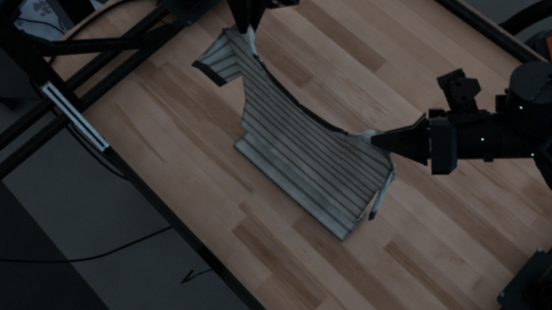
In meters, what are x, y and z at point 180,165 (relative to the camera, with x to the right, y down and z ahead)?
(-0.192, 0.021, 1.065)

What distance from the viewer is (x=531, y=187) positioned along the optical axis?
101.2 centimetres

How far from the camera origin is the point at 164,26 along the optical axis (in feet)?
3.773

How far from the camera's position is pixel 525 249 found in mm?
971

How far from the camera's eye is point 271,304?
3.148 feet

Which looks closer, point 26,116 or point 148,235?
point 26,116

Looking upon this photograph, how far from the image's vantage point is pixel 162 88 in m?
1.130

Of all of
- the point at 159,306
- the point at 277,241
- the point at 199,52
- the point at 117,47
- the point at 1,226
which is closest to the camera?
the point at 277,241

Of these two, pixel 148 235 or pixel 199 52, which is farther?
pixel 148 235

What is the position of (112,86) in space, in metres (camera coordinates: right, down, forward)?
(-0.349, -0.147, 1.132)

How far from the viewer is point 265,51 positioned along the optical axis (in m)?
1.149

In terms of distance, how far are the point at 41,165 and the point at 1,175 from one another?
0.883 m

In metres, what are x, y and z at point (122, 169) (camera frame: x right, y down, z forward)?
(-0.302, 0.029, 1.046)

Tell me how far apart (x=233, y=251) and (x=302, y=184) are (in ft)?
0.604

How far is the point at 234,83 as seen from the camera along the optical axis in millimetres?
1125

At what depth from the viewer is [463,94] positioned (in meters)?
0.617

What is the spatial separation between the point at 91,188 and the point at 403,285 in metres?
1.260

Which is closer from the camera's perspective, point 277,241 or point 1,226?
point 277,241

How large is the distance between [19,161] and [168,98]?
0.327 m

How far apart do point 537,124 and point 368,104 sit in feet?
1.721

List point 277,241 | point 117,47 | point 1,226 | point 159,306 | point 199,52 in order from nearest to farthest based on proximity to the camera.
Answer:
point 277,241 → point 117,47 → point 199,52 → point 159,306 → point 1,226

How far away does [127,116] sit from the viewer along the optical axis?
1111 millimetres

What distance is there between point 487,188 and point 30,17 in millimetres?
1531
